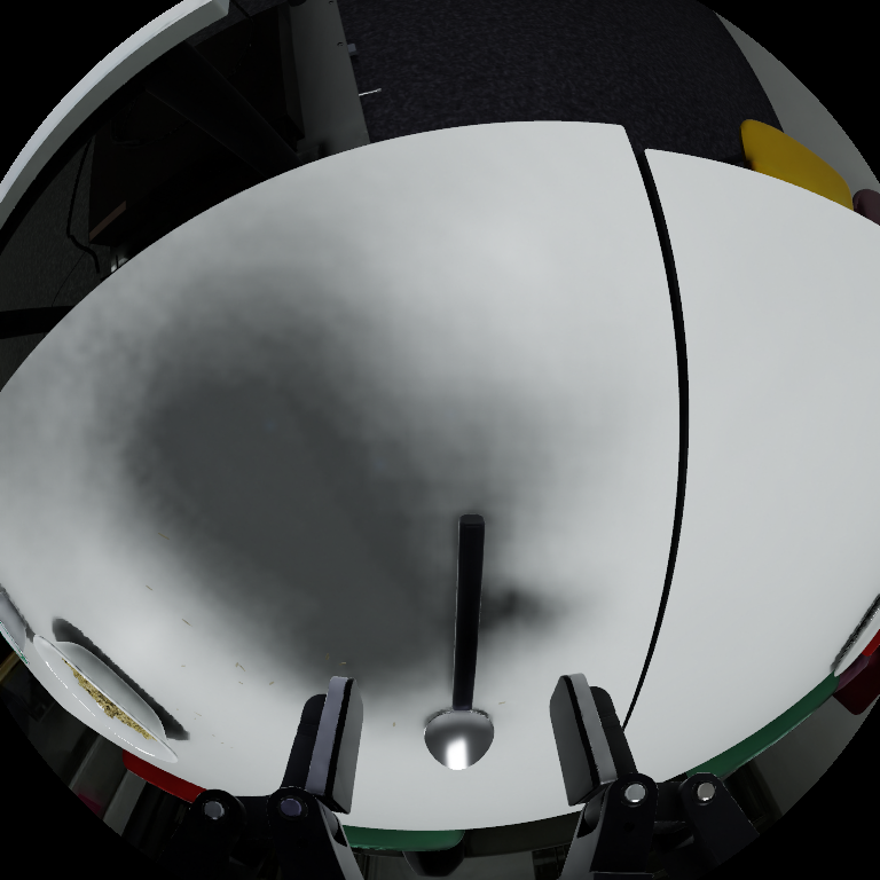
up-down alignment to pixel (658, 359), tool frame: Up 3.7 inches.
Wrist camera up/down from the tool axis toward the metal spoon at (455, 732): Down.
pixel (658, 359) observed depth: 4.2 inches.
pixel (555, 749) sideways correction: Right 3.4 inches.
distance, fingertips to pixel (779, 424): 7.1 inches.
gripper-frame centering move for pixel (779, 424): Right 6.3 inches and up 2.8 inches.
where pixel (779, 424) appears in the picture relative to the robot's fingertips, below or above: Above.
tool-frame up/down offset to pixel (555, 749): Down 7.8 inches.
